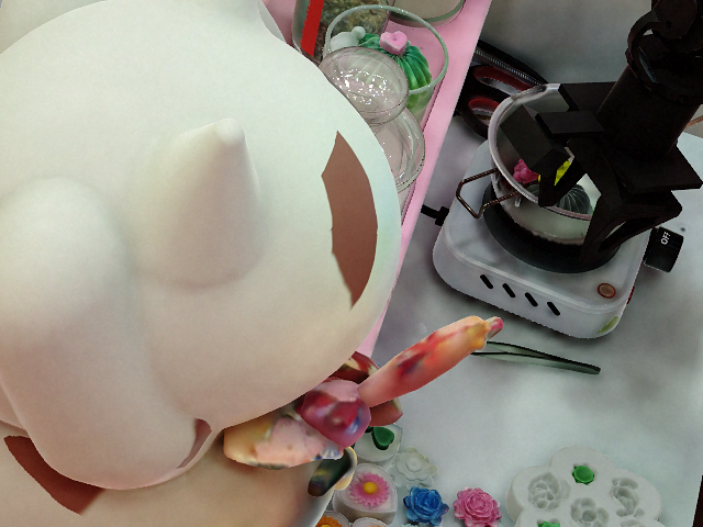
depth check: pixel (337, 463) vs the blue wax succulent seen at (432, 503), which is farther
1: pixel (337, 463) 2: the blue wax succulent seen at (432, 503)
2
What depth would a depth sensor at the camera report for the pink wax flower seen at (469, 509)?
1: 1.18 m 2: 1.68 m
2
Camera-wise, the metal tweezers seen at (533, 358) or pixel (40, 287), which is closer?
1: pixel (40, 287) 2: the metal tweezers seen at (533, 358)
1
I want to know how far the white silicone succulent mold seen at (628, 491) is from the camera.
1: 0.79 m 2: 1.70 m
2
